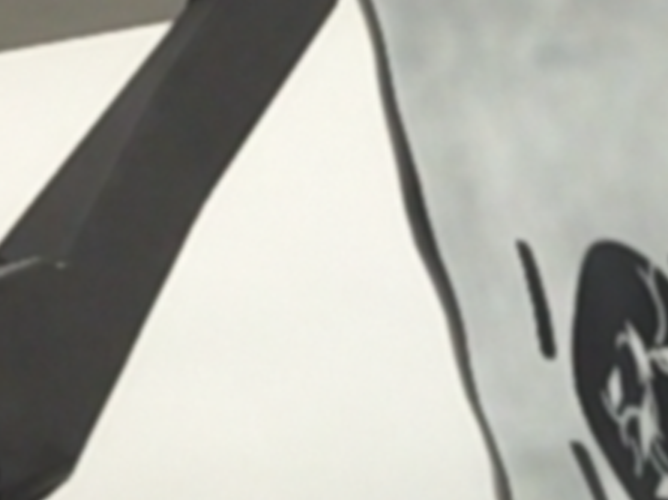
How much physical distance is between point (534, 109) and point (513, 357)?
26 mm

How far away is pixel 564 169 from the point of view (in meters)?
0.489

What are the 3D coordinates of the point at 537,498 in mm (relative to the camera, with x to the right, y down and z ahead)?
(21, 25, 501)

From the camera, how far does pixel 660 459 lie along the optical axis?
481 mm

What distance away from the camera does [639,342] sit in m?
0.483

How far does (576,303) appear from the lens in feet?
1.612

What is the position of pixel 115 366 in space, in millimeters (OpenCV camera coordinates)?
(-17, 9, 378)

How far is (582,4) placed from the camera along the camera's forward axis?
483 mm

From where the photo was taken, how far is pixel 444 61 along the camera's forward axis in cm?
50.6

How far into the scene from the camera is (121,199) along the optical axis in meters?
0.388

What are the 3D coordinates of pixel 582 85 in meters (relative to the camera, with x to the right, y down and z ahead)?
(0.024, -0.016, 0.486)

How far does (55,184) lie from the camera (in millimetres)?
398

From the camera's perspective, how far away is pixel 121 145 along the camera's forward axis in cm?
39.5

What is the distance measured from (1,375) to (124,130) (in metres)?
0.040
